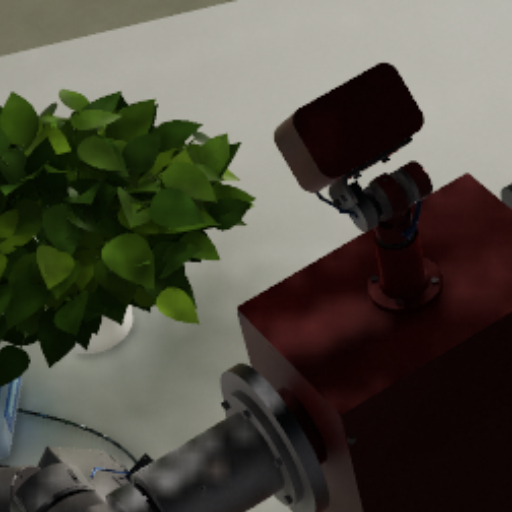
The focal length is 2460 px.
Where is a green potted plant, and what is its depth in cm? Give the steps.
Position in the image: (108, 246)
Endpoints: (30, 103), (108, 349)
Size in pixels = sqrt((108 - 30)^2 + (349 - 103)^2) = 258 px
Actual size ≈ 33.8 cm
Depth = focal length * actual size / size in pixels = 2460 * 33.8 / 258 = 322.3 cm
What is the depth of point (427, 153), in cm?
334.7
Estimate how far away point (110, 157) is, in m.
2.983
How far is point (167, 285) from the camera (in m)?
2.955
